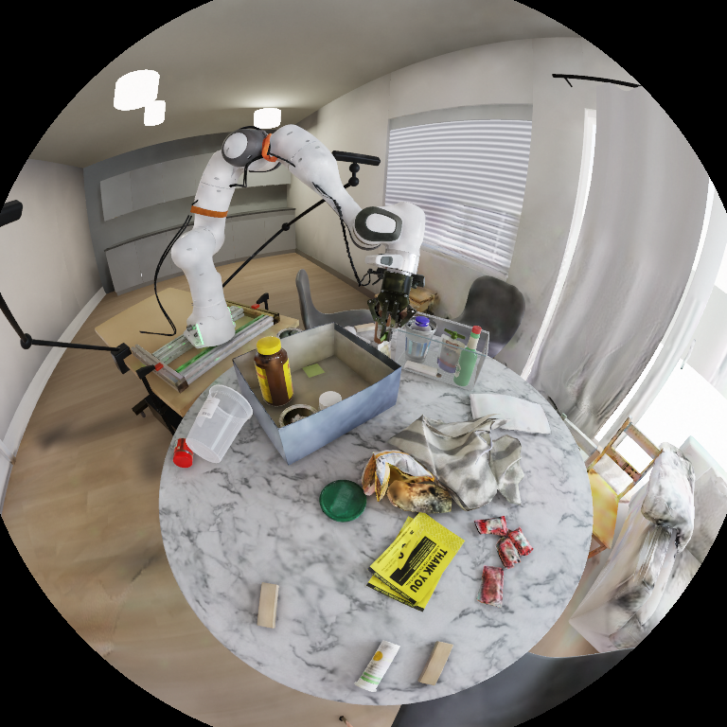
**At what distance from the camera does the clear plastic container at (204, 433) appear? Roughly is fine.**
0.45 meters

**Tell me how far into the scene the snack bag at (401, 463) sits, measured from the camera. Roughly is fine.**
0.45 meters

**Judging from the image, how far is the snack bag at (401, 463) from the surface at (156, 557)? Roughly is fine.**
1.29 meters

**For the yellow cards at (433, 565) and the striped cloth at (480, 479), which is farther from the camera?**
the striped cloth

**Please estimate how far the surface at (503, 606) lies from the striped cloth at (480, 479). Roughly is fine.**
0.25 meters

